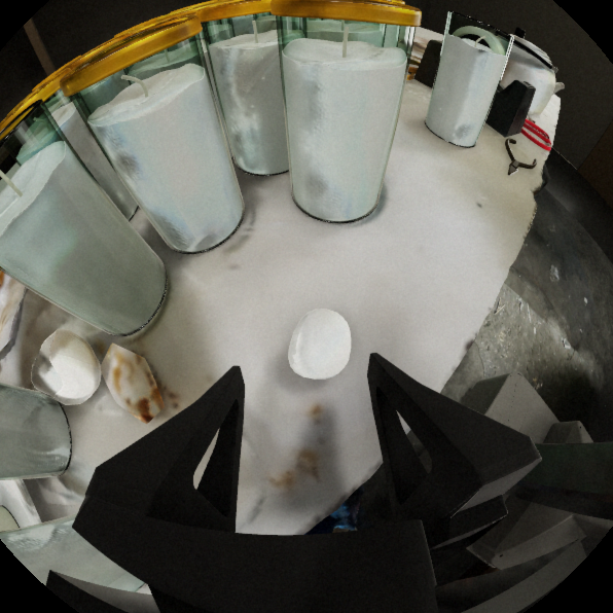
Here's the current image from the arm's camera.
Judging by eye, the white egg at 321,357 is 123mm from the camera.
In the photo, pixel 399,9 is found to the right of the gripper.
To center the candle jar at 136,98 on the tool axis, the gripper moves 68mm left and 118mm up.
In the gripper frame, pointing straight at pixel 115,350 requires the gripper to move down.
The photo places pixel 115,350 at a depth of 149mm.
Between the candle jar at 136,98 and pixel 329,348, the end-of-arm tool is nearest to pixel 329,348.
